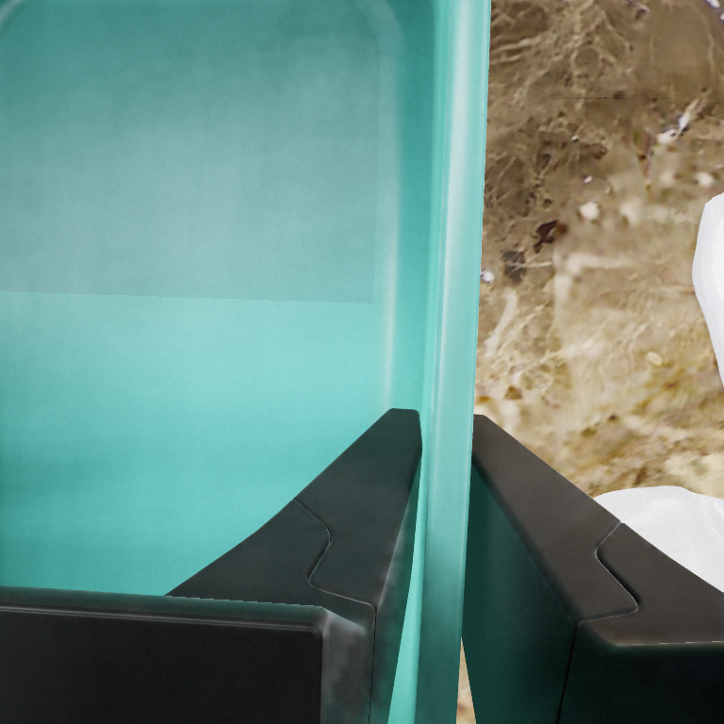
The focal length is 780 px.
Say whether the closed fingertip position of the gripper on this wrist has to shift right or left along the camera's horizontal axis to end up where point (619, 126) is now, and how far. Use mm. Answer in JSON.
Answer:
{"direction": "right", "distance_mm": 81}

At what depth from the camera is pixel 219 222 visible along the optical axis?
229 millimetres

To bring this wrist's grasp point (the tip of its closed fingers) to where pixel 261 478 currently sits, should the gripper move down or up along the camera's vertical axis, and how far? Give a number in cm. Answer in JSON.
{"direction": "down", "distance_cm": 2.1}

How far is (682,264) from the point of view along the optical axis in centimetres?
26.6

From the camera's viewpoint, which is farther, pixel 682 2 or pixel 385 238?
pixel 682 2

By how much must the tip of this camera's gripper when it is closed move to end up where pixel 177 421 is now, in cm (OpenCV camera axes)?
(-6.2, 0.5, 11.7)

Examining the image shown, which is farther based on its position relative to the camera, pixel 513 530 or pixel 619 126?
pixel 619 126

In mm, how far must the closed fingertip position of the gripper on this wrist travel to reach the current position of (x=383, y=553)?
45

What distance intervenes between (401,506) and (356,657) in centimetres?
2.7

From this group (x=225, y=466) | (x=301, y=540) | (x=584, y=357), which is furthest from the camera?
(x=584, y=357)

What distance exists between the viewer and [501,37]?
11.00 inches

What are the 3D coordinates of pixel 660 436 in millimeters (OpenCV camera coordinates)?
(100, 25, 262)

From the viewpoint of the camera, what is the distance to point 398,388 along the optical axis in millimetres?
218

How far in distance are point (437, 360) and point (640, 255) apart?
21.3 centimetres

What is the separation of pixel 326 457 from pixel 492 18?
17.1 centimetres

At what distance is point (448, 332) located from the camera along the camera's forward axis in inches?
3.04

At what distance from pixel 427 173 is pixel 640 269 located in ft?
0.311

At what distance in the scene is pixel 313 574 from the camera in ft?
0.198

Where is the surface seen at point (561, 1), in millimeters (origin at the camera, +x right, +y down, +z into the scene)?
(71, -128, 278)

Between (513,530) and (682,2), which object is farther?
(682,2)

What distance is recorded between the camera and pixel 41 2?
9.46 inches

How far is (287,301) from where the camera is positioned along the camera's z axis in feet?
0.738

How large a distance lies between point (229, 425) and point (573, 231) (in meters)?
0.136

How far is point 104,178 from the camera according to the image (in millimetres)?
234

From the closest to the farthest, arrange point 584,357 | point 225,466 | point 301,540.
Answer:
point 301,540, point 225,466, point 584,357

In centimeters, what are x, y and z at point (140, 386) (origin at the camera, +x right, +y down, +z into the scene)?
(-6.4, 0.7, 22.7)

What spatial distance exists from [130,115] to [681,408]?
7.84 inches
